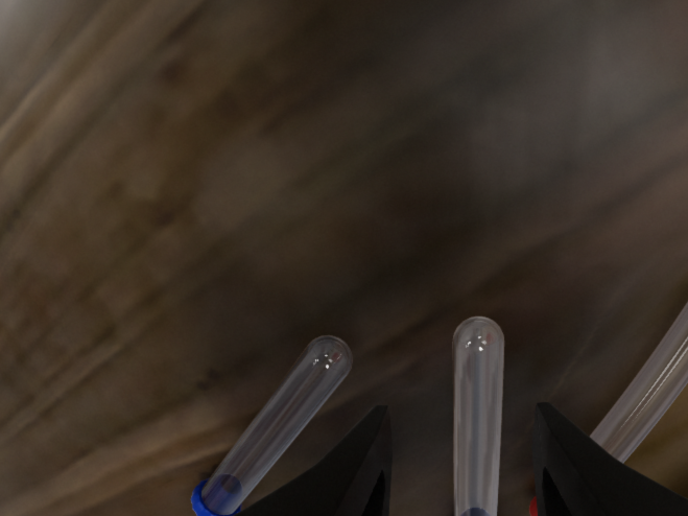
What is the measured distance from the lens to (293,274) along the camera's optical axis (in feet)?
0.395

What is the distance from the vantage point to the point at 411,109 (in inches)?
3.94

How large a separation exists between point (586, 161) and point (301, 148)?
59mm

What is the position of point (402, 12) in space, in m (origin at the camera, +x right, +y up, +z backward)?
(0.010, 0.047, -0.093)

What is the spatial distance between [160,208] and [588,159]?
0.097m

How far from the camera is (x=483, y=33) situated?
0.299 ft

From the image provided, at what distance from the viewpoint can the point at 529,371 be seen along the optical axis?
0.119 meters

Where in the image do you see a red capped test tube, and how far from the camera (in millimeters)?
(614, 431), 111 millimeters

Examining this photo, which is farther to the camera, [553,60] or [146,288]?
[146,288]

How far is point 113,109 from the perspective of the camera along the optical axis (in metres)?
0.114

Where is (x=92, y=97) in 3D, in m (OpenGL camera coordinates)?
(-0.062, 0.036, -0.114)

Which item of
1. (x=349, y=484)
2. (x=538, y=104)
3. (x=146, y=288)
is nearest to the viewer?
(x=349, y=484)

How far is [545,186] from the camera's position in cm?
10.1

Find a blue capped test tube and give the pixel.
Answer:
(477,425)

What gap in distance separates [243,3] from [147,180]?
0.047 m

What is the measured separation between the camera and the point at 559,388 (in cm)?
12.0

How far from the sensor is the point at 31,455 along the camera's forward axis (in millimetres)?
183

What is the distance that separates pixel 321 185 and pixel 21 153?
87mm

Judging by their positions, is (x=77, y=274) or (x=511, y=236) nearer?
(x=511, y=236)
